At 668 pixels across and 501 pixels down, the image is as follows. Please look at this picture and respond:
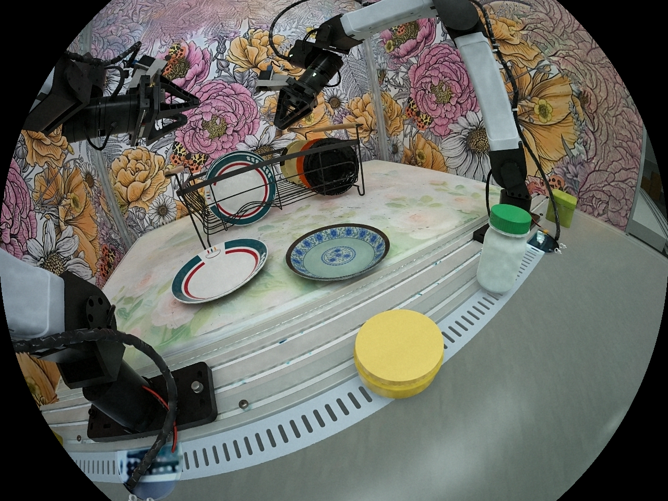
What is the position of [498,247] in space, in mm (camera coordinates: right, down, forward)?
(171, -3, 197)

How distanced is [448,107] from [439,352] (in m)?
0.821

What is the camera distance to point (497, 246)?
19.9 centimetres

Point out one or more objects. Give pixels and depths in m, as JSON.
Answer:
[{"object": "blue patterned plate", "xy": [365, 252], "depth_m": 0.339}, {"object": "yellow round jar", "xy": [408, 389], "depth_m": 0.141}, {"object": "white bottle", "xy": [497, 254], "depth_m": 0.201}, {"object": "black wire dish rack", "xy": [348, 126], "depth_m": 0.538}, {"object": "white plate", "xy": [239, 266], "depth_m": 0.358}]

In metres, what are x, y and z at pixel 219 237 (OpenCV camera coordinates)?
(-0.269, -0.030, 0.499)

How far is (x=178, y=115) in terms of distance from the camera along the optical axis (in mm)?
273

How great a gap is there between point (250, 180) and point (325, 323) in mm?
433

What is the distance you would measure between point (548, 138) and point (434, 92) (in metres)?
0.443

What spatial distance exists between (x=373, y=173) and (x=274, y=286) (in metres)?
0.618

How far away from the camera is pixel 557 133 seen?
34.4cm

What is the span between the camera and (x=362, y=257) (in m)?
0.329

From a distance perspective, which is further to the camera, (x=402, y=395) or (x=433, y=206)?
(x=433, y=206)

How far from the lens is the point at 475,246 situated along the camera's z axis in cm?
31.6

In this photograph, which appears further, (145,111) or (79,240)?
(79,240)

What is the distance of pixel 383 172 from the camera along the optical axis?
78.2 cm

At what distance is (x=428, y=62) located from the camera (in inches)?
23.38

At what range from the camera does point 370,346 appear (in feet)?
0.552

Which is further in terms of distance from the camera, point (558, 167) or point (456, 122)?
point (456, 122)
